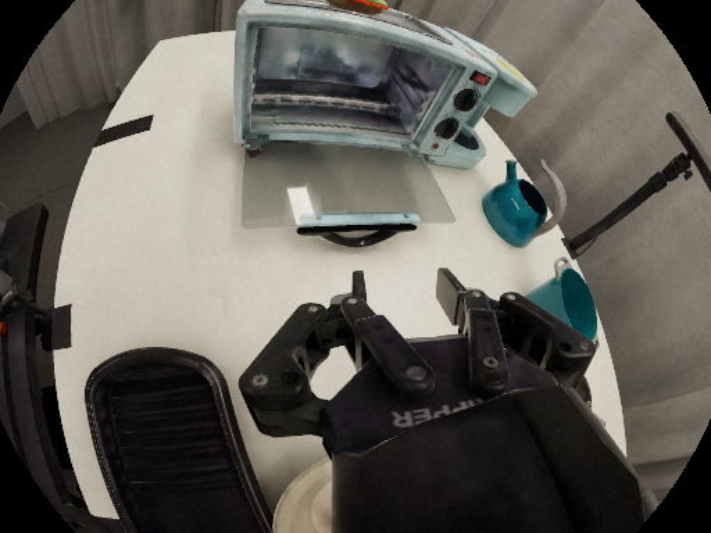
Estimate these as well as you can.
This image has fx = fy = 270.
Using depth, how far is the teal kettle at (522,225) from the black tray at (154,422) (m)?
0.533
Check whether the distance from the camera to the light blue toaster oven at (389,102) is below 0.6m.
Yep.
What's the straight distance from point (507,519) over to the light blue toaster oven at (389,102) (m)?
0.521
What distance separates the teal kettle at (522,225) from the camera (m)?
0.363
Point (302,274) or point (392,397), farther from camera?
point (302,274)
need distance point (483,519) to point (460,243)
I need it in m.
0.372
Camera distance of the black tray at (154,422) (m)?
0.164
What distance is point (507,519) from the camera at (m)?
0.019
